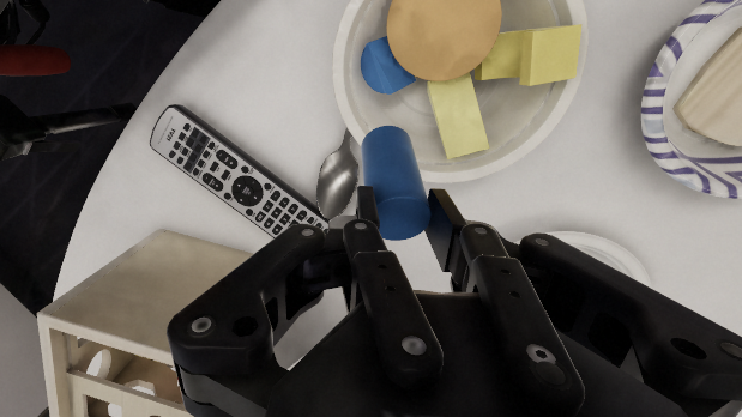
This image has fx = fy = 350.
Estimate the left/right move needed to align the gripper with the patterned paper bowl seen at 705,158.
241 mm to the right
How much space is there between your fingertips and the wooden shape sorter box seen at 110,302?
approx. 238 mm
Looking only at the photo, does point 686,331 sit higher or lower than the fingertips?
lower
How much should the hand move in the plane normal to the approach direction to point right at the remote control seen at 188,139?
162 mm to the left; 11 mm down
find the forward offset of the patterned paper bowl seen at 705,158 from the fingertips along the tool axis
approx. 103 mm
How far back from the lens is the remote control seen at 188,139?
approx. 314 mm
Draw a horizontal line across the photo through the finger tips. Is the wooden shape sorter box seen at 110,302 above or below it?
below
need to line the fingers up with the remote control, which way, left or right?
left
